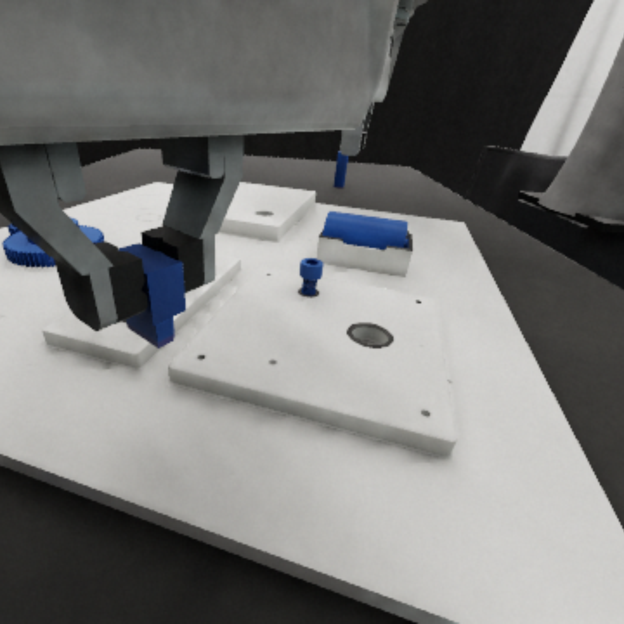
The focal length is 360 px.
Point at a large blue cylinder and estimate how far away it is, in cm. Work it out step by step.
Position in the image: (378, 236)
Edges: (324, 225), (405, 236)
Span in the image = √((405 - 324)² + (236 - 225)²) = 82 px
Real span ≈ 5.7 cm
Distance from the camera = focal length × real span / span in the image = 360 × 5.7 / 82 = 25.0 cm
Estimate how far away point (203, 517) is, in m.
0.102
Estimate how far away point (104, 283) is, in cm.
8.8
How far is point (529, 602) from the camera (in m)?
0.089
